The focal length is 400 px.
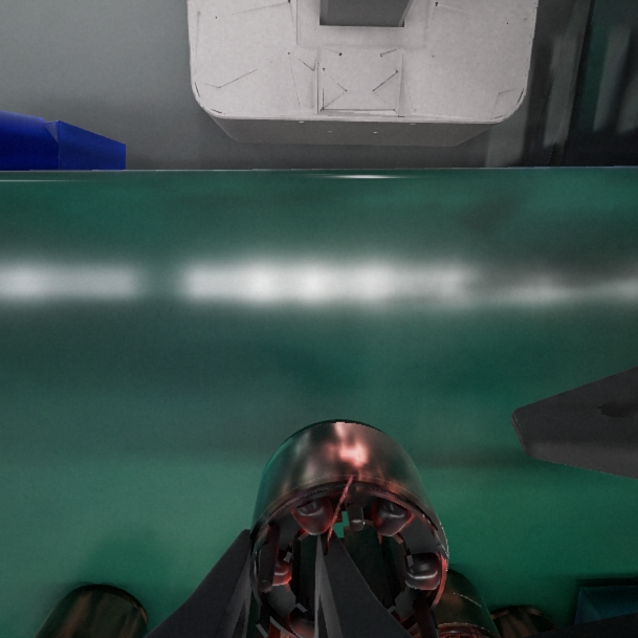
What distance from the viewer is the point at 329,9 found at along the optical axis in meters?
0.54

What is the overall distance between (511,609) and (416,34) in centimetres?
67.9

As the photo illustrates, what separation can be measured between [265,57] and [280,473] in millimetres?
643

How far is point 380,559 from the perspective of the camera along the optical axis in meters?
0.11

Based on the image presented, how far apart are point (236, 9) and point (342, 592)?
708 millimetres

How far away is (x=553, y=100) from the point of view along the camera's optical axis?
795mm

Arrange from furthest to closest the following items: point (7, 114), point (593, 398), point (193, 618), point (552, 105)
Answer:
point (552, 105) > point (7, 114) > point (593, 398) > point (193, 618)

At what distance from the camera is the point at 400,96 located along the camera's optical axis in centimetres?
60.2

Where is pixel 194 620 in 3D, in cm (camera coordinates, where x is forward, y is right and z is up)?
(6.2, -2.0, -4.8)

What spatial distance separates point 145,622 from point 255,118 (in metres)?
0.61

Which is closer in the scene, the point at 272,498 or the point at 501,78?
the point at 272,498

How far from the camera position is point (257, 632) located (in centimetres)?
17.4

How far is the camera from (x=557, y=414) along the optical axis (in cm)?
8.1

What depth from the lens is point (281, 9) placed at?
22.50 inches

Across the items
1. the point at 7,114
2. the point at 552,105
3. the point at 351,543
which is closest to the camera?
the point at 351,543

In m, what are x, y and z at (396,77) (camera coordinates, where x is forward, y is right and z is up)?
(0.596, 0.114, 0.357)

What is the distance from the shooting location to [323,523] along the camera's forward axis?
3.47 inches

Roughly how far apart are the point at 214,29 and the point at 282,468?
2.195 ft

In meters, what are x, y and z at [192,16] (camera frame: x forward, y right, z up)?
(0.569, -0.182, 0.431)

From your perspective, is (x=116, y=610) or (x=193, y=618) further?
(x=116, y=610)

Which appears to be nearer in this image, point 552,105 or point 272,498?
point 272,498

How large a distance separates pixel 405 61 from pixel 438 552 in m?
0.67

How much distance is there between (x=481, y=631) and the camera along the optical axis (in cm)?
16.7
